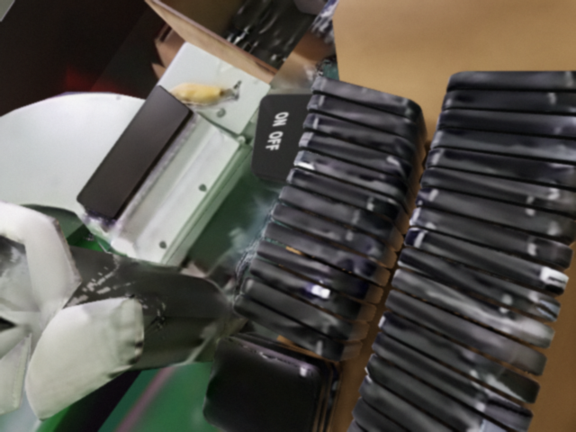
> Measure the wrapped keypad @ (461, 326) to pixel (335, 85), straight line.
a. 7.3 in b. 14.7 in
a.
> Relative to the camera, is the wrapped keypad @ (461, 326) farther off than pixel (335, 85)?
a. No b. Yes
a.
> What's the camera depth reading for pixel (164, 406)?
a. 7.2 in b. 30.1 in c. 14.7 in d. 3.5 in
c.
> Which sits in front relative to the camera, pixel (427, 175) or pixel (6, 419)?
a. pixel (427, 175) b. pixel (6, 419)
a.
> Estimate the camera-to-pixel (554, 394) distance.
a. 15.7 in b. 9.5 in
b.
